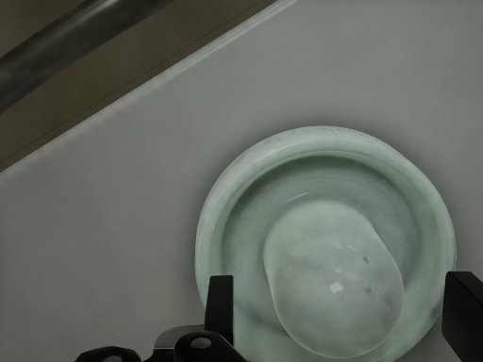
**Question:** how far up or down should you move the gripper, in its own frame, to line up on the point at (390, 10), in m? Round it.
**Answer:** Up by 0.09 m.

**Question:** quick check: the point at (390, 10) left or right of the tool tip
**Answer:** Right.

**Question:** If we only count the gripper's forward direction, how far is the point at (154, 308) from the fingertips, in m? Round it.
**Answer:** 0.05 m.

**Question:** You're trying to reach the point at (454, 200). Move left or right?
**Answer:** Right.

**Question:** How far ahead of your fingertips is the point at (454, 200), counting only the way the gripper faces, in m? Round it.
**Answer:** 0.05 m.

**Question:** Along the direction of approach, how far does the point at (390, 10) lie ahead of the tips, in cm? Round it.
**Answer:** 6 cm.

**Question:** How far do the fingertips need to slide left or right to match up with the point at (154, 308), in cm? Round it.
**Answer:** Left by 7 cm.

